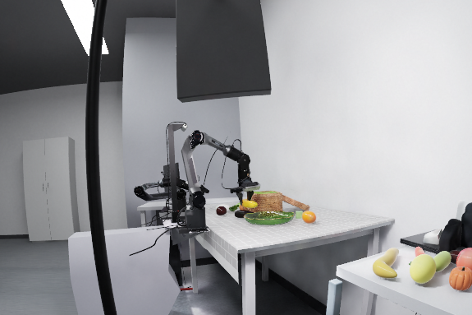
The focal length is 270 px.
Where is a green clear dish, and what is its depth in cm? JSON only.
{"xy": [263, 216], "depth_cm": 135.6}
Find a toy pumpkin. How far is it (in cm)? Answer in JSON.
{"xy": [465, 275], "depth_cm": 35.6}
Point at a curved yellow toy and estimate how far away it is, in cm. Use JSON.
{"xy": [378, 267], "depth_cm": 53.0}
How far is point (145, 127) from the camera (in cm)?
272.4
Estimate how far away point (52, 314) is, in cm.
164.4
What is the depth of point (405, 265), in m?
0.571
